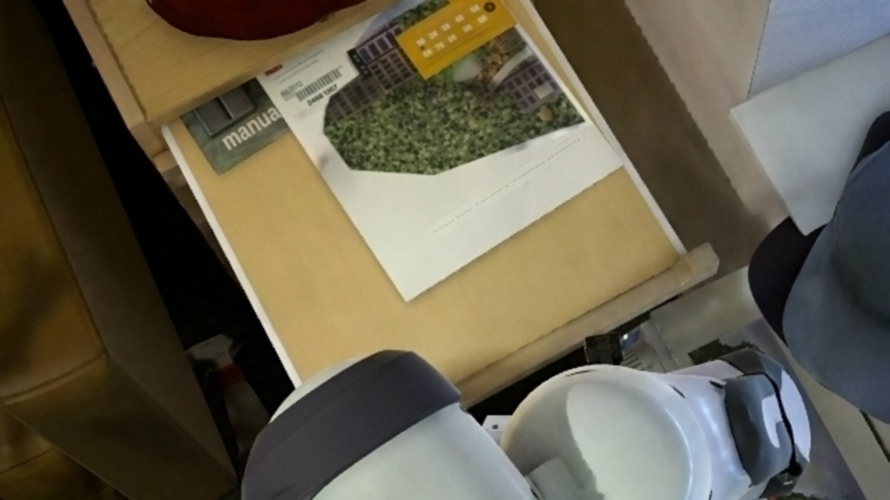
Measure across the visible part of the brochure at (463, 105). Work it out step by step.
Physical size ≈ 22.6 cm
Endpoints: (332, 192), (542, 53)
Apparent size = √((542 − 332)² + (192 − 53)²) = 252 px
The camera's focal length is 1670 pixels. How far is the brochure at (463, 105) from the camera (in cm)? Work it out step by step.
Depth = focal length × physical size ÷ apparent size = 1670 × 22.6 ÷ 252 = 149.8 cm
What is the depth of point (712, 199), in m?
1.66
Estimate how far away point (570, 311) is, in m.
1.42
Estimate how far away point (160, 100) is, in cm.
147.5
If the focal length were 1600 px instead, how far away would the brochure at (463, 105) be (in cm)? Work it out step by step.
Depth = focal length × physical size ÷ apparent size = 1600 × 22.6 ÷ 252 = 143.5 cm
